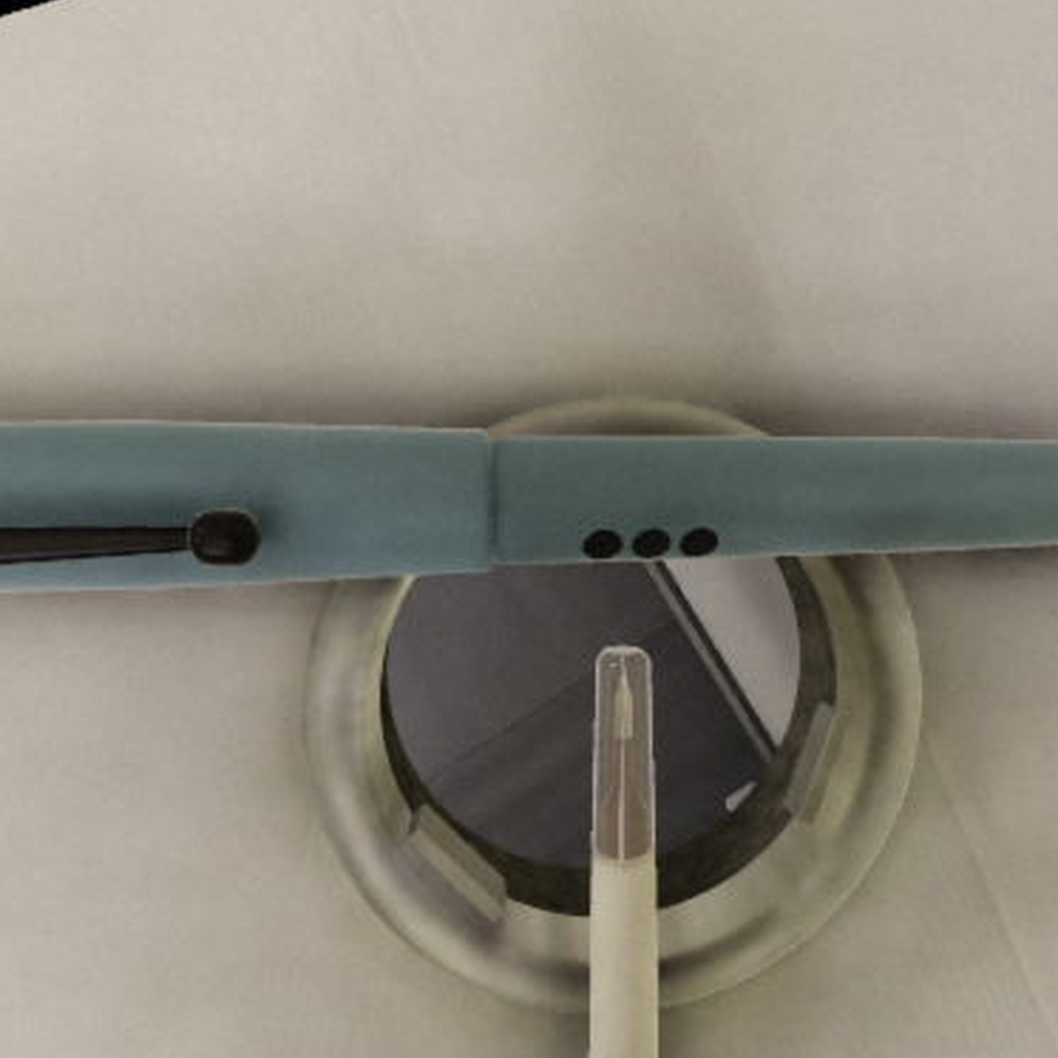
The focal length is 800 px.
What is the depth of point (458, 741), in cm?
83.7
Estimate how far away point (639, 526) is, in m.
0.073
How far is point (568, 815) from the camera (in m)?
0.861
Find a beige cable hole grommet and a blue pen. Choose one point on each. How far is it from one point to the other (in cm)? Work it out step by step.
Beige cable hole grommet: pixel (407, 892), depth ≈ 8.6 cm
Blue pen: pixel (602, 492), depth ≈ 7.2 cm
Gap in the image plane ≈ 4.7 cm
Depth gap = 8.6 − 7.2 = 1.4 cm
Straight-line distance = √(gap in the image plane² + depth gap²) = √(4.7² + 1.4²) = 4.9 cm
